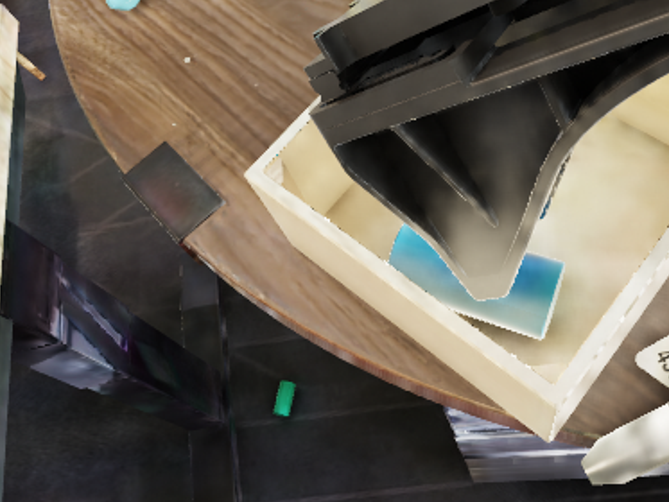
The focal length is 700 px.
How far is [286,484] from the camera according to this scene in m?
1.29

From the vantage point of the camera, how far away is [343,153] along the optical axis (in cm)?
18.8

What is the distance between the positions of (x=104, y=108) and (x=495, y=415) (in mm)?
244

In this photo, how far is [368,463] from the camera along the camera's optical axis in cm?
126.6

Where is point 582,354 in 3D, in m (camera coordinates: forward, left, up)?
(0.199, -0.071, -0.029)

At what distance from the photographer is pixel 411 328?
0.850ft

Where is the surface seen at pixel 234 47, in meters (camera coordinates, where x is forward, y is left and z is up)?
(0.360, 0.051, 0.106)

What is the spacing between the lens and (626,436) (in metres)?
0.24

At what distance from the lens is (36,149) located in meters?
1.76

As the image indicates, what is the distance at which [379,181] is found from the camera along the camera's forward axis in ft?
0.65

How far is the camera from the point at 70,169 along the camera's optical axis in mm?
1707

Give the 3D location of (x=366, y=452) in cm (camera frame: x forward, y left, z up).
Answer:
(127.4, -6.1, -35.6)

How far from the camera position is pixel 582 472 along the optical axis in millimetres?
1063

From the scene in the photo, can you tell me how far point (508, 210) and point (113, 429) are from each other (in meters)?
1.35

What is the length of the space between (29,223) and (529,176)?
1.66 metres

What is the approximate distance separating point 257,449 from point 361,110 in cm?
122.6

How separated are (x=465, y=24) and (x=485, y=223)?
57 millimetres
